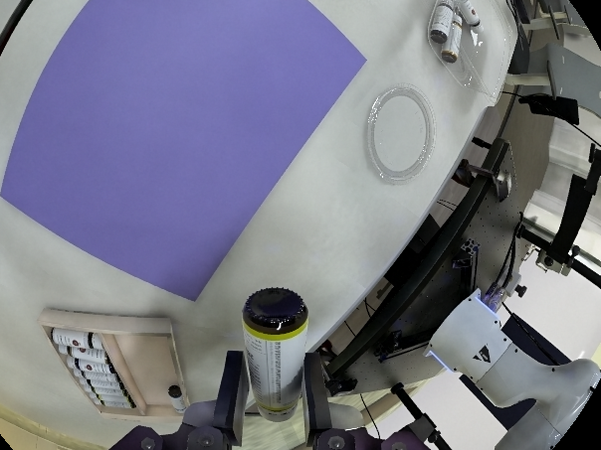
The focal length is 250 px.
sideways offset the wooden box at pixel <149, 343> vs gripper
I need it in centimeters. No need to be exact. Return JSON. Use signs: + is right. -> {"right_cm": -17}
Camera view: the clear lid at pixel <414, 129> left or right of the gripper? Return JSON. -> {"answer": "right"}
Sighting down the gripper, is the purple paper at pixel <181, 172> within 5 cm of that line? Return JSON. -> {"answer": false}
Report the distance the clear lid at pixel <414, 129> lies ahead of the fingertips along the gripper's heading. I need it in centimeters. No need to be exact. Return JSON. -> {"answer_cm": 22}
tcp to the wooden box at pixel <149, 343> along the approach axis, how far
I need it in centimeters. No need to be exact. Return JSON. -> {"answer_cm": 12}
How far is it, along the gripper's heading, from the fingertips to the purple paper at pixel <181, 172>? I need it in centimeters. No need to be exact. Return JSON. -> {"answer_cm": 13}
